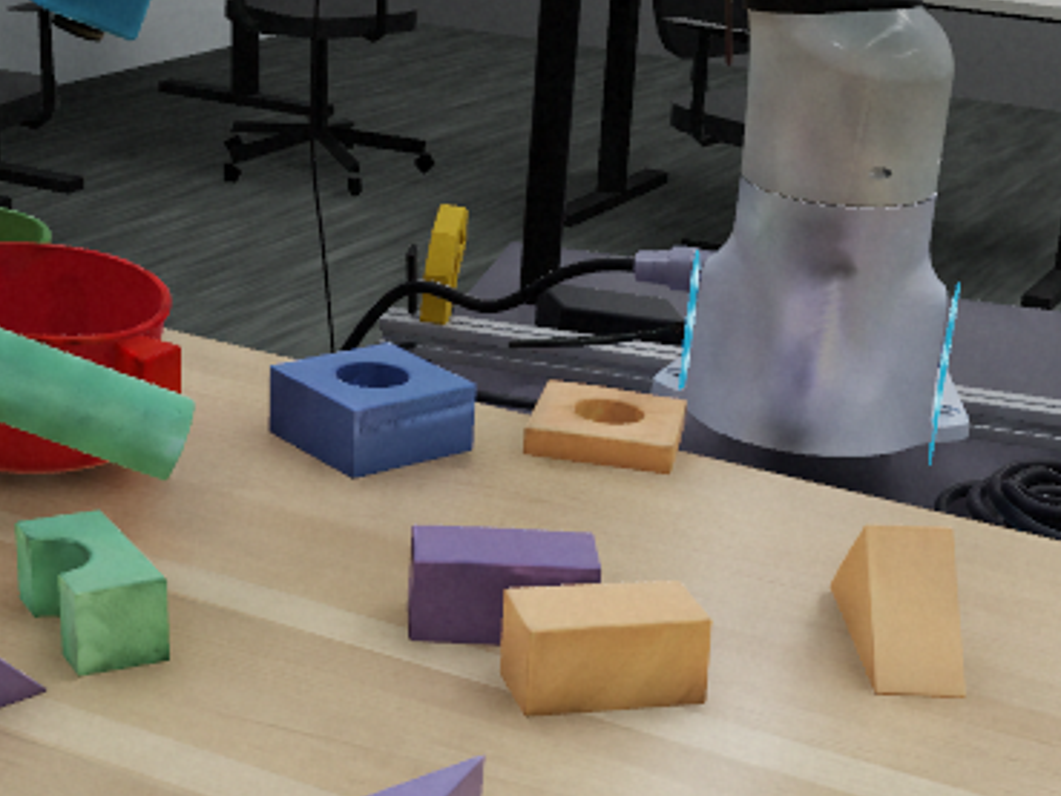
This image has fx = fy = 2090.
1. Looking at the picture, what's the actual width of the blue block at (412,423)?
about 110 mm
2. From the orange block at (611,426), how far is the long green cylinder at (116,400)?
about 285 mm
